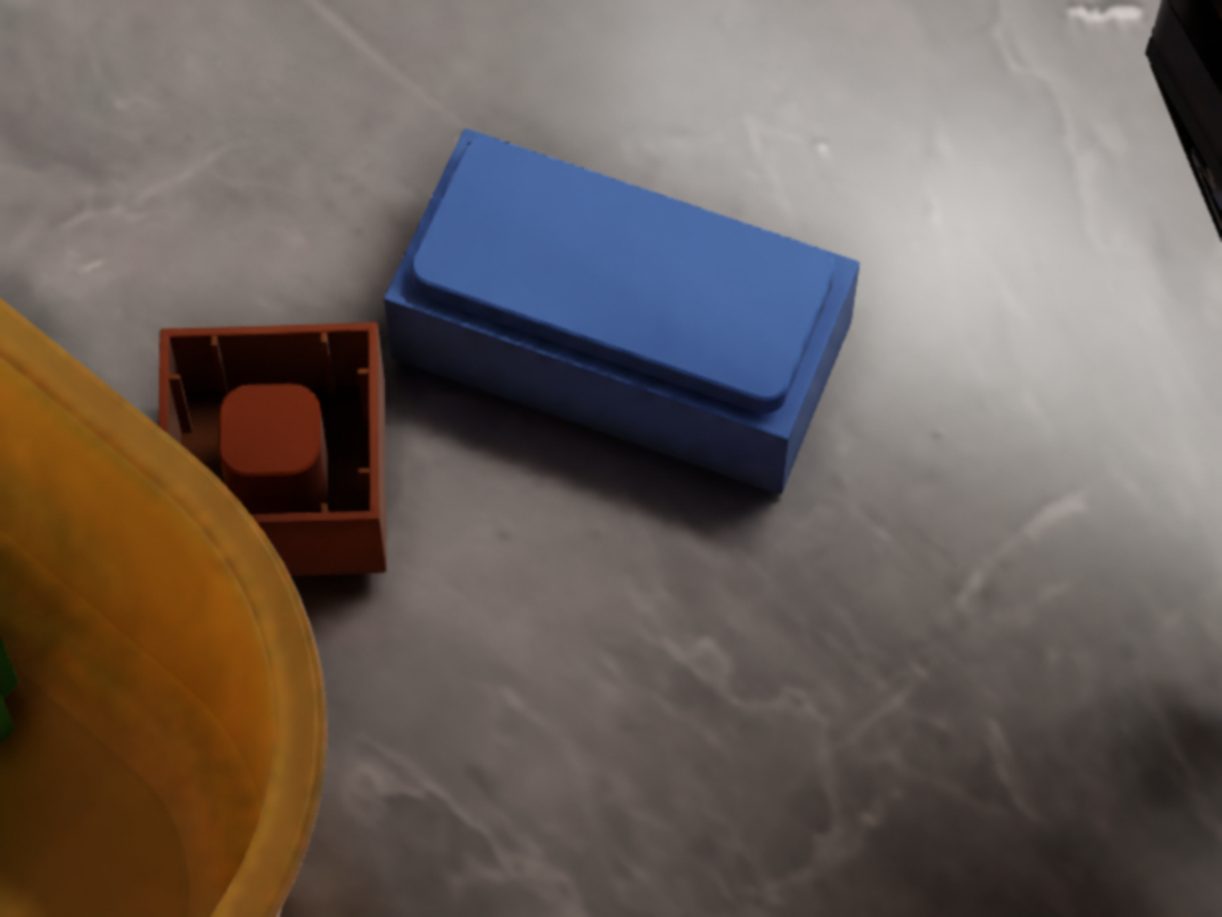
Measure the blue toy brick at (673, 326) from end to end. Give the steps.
Actual size ≈ 6.5 cm
Opposite edges: (413, 235), (827, 380)
Apparent size = √((827 - 413)² + (380 - 235)²) = 439 px
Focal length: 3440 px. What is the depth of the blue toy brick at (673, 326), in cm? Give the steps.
Depth = focal length · actual size / apparent size = 3440 · 6.5 / 439 = 50.9 cm
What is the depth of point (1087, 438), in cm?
52.2
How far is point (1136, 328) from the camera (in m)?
0.530
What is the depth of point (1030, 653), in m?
0.507
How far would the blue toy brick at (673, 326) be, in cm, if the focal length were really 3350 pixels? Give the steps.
Depth = focal length · actual size / apparent size = 3350 · 6.5 / 439 = 49.6 cm
